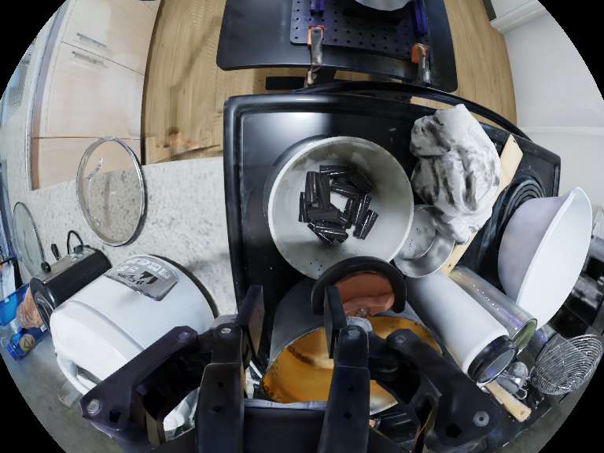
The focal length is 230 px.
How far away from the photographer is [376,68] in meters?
0.355

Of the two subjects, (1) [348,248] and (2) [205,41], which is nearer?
(1) [348,248]

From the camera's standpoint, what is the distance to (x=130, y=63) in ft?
2.453

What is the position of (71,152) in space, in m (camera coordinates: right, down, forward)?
(-0.940, -0.303, 0.534)

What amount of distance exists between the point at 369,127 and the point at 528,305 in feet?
1.642

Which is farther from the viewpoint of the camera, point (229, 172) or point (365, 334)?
point (229, 172)

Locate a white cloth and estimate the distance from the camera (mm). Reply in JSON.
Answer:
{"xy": [459, 156], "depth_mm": 236}

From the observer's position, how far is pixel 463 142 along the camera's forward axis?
20.8 cm

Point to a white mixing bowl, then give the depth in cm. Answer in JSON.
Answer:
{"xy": [546, 233], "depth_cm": 18.4}

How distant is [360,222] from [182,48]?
1.507 m

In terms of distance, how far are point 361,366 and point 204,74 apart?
4.710 feet

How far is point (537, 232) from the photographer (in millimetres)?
208

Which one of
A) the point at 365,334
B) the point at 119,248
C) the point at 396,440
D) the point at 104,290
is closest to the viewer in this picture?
the point at 365,334

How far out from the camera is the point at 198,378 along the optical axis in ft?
0.252

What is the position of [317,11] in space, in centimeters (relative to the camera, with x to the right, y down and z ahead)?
(3.0, -41.6, 29.4)

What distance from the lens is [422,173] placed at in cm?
27.7

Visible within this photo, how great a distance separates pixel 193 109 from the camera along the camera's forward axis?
106.1 cm

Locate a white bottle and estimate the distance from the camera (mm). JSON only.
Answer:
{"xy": [476, 336], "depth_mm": 171}

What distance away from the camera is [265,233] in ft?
1.072

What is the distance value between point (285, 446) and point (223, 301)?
0.412m

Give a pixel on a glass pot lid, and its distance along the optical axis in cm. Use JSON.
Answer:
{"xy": [106, 194], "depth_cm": 31.2}

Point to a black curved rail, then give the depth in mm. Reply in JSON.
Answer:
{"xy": [395, 87], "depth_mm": 308}
